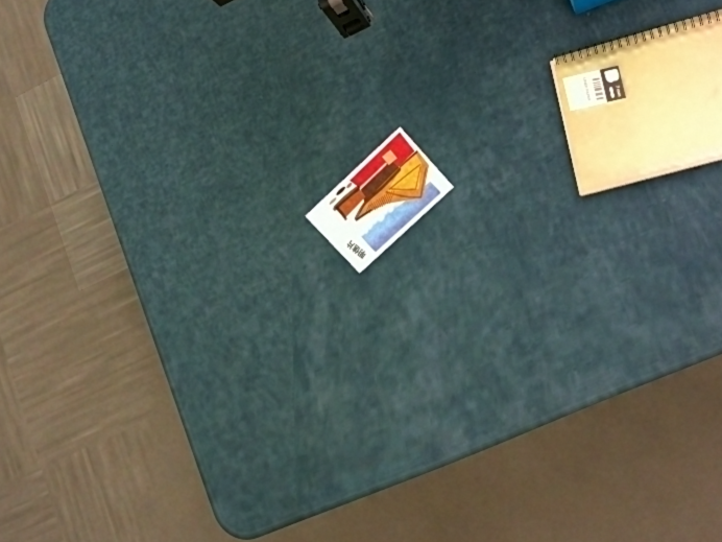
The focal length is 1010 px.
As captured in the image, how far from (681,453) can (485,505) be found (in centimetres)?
35.1

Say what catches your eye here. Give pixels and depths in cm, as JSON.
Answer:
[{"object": "tan spiral notebook", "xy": [642, 109], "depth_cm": 106.9}, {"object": "white picture card", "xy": [387, 187], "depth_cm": 114.0}]

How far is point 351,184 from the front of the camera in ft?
3.778

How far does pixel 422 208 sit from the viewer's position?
1.127m

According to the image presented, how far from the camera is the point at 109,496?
6.570 feet

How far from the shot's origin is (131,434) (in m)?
2.004

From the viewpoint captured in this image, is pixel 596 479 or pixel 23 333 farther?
pixel 23 333

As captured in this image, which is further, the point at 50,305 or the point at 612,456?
the point at 50,305

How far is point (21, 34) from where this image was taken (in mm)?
2171

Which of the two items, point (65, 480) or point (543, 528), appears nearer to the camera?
point (543, 528)

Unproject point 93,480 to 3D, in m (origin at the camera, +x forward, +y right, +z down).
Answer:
(2.015, -0.528, 0.414)

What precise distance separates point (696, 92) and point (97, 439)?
1403 millimetres

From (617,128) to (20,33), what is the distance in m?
1.530

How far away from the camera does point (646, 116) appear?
3.500 ft

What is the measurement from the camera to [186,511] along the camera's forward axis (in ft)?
6.420

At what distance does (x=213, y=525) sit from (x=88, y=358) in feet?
1.384

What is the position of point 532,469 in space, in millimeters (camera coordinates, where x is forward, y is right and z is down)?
(1793, 303, 350)

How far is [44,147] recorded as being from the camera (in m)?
2.126
